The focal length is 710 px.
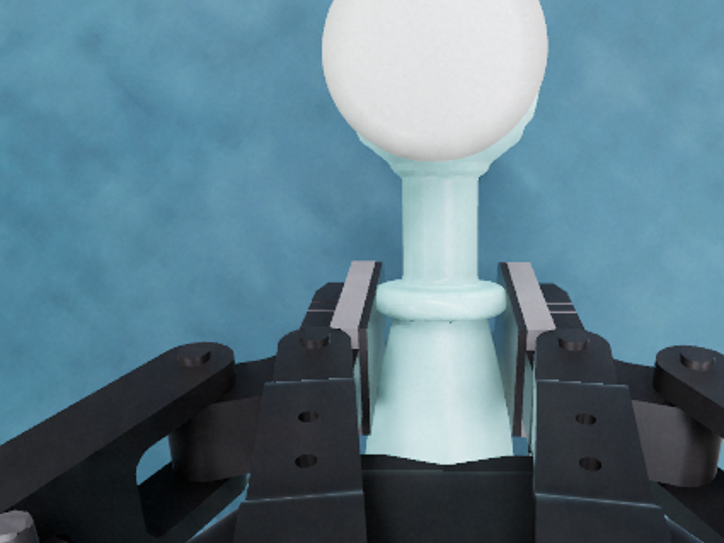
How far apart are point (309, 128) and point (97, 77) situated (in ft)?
0.223

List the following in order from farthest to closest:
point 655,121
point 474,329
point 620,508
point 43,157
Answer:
point 43,157
point 655,121
point 474,329
point 620,508

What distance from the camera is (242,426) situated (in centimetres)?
11.3

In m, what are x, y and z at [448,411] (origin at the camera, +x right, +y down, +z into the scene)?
(0.017, 0.027, 0.133)

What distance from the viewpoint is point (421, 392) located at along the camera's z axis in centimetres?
13.5

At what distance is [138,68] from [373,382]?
14.1 cm

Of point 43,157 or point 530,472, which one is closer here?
point 530,472

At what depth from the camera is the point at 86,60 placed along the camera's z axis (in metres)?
0.229

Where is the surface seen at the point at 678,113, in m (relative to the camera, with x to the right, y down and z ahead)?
(0.093, -0.046, 0.202)

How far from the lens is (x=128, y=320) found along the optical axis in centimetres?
21.9

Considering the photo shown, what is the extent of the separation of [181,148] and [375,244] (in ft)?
0.218

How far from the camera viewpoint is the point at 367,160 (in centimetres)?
21.4

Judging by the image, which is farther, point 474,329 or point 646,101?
point 646,101

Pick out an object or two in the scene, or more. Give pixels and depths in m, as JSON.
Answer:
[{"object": "mint green toy hammer", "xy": [452, 79], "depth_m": 0.103}]

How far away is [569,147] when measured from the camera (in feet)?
0.675

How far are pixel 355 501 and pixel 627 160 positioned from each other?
0.165 meters

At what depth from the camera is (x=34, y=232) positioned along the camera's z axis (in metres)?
0.226

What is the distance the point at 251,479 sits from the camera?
0.252 feet
